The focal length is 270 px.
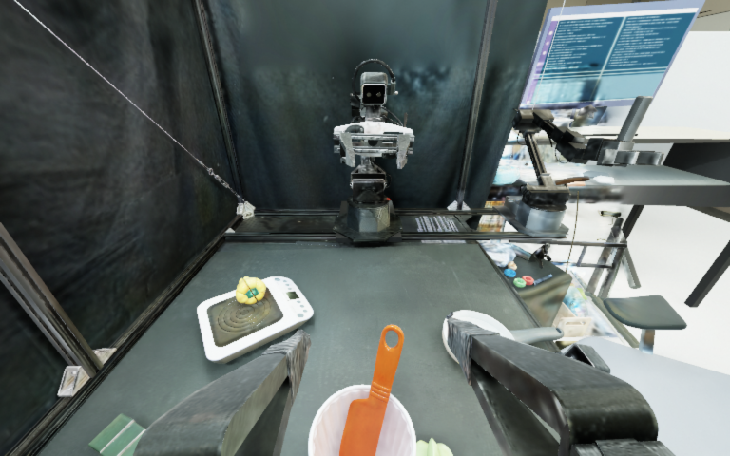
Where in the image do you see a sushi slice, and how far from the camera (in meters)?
(121,444), 0.310 meters

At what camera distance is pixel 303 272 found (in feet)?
2.154

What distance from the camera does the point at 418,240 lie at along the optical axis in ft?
2.593

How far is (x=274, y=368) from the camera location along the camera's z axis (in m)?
0.096

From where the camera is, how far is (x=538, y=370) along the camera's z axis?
0.248ft

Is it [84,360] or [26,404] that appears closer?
[26,404]

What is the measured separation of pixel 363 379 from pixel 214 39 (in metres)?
0.896

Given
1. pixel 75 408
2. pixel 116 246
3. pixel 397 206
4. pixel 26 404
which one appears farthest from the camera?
pixel 397 206

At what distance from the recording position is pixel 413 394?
395mm

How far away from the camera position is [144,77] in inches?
20.84

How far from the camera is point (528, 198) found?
753 mm

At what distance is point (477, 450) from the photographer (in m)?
0.334

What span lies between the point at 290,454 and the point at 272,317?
206 millimetres

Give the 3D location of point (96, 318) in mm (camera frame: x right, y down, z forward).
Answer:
(-429, 145, 430)

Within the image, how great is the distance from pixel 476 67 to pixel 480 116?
13.9 centimetres

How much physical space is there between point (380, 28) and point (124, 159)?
67.4 centimetres

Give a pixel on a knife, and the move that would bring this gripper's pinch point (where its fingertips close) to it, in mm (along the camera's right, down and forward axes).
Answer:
(354, 438), offset (-18, 173, 148)

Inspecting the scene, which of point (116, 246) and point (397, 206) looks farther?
point (397, 206)

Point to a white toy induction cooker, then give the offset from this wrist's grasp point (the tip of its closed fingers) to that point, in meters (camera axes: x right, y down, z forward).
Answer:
(227,329), offset (-0.242, 0.120, 0.319)

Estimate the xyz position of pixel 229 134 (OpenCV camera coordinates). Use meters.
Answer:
(-0.411, -0.284, 0.814)
